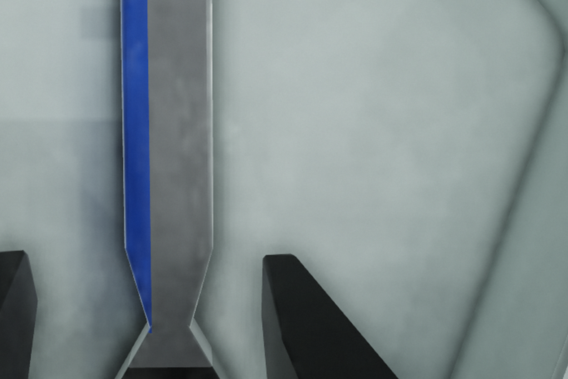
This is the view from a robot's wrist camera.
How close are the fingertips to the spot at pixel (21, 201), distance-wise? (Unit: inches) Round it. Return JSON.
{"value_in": 1}
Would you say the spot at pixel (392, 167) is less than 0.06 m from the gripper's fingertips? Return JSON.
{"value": true}
